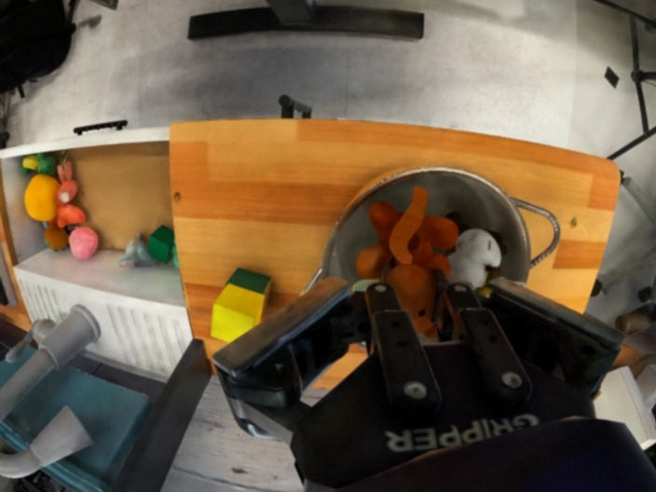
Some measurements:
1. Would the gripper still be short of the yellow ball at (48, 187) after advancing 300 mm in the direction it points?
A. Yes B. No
B
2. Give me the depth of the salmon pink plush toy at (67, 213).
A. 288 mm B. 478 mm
A
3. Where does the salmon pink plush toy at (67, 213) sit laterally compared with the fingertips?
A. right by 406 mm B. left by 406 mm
B
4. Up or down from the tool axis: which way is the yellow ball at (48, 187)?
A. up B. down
A
